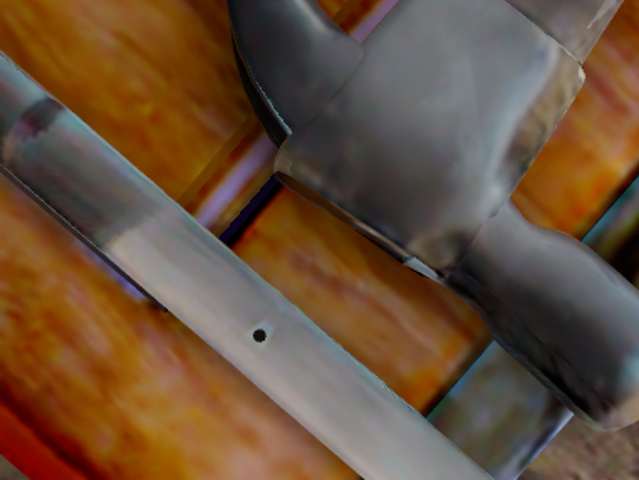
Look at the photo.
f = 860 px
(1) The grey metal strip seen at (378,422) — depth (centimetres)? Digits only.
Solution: 18.0
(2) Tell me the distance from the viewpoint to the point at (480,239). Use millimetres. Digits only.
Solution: 164
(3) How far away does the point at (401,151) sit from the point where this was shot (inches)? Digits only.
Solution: 6.3
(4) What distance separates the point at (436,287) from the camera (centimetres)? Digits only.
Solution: 18.9
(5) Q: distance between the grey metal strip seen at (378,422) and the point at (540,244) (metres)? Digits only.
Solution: 0.049
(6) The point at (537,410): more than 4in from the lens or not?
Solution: Yes.
